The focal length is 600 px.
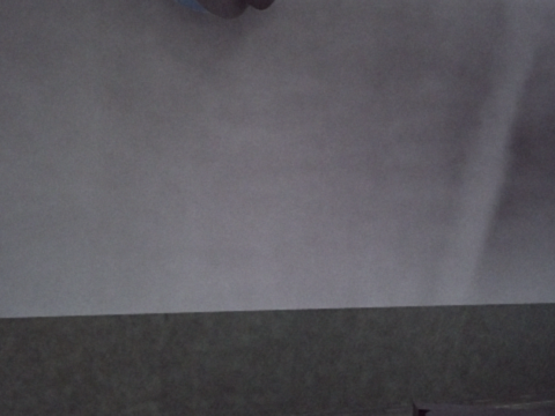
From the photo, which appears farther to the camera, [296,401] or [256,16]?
[296,401]

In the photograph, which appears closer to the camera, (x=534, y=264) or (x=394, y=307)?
(x=534, y=264)

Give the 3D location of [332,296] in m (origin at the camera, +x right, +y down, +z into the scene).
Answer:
(0.014, 0.022, 0.148)

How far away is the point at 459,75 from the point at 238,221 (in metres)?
0.059

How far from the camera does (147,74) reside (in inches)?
4.60

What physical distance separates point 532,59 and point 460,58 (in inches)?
0.73

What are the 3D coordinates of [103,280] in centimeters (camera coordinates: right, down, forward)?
(-3.8, 1.6, 13.1)

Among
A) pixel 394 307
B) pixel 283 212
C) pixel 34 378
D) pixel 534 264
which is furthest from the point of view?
pixel 394 307

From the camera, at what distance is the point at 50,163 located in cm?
11.9

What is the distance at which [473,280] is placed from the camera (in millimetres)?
157

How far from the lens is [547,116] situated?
5.62 inches

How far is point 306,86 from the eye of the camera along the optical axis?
125 millimetres

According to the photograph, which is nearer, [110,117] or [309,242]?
[110,117]

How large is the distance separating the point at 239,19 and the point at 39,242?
0.061m

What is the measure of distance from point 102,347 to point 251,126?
79.8 centimetres

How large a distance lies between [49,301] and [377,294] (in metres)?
0.078

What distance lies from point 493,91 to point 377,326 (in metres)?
0.860

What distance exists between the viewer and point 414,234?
0.146m

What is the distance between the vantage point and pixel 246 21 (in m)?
0.118

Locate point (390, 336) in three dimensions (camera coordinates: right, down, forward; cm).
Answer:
(18.6, 21.2, 97.6)

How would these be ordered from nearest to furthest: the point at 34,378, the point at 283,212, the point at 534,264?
the point at 283,212 → the point at 534,264 → the point at 34,378

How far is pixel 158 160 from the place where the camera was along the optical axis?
0.406 feet

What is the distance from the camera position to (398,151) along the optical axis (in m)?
0.137
